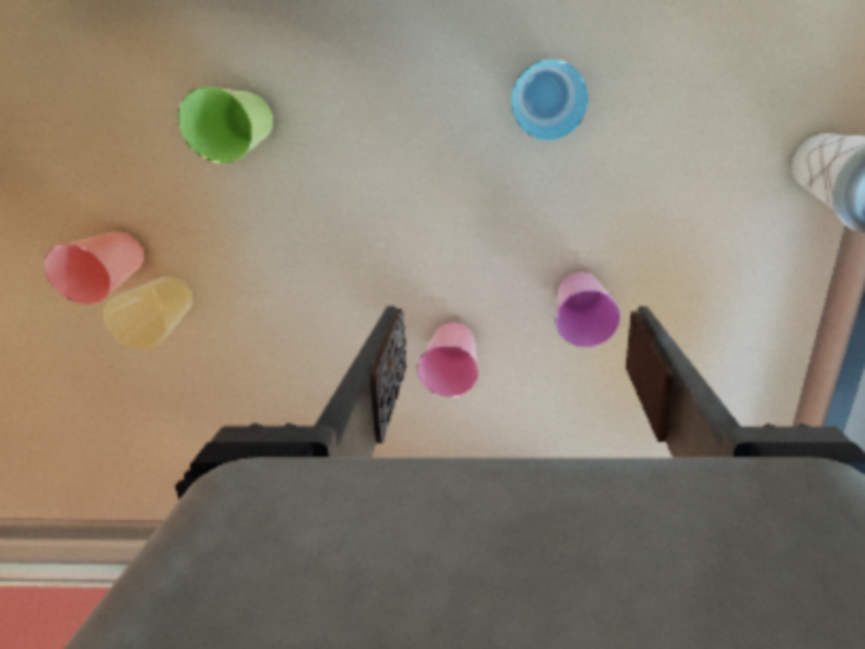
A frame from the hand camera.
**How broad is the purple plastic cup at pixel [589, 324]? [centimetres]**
About 8.1 cm.

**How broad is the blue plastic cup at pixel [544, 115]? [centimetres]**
About 7.7 cm.

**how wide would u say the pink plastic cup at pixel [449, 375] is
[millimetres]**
About 77 mm.

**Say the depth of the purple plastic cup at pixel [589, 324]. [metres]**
About 0.678 m.

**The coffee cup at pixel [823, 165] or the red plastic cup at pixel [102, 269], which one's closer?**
The coffee cup.

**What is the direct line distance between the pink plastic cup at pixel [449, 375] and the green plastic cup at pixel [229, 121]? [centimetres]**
About 40.1 cm.

